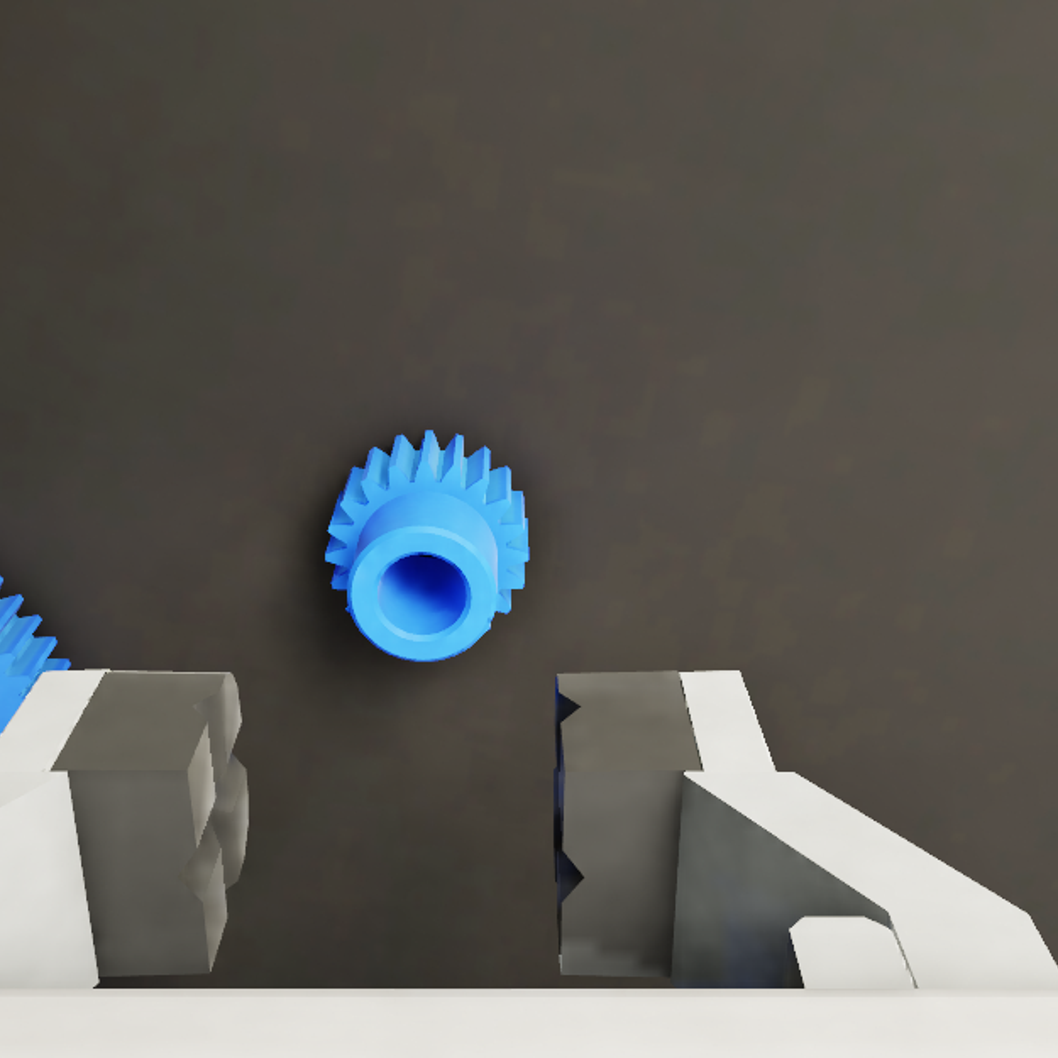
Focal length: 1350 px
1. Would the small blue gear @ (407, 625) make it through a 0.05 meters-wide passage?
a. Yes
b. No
a.
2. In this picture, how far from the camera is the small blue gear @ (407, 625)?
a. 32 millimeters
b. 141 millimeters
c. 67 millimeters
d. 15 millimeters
b.
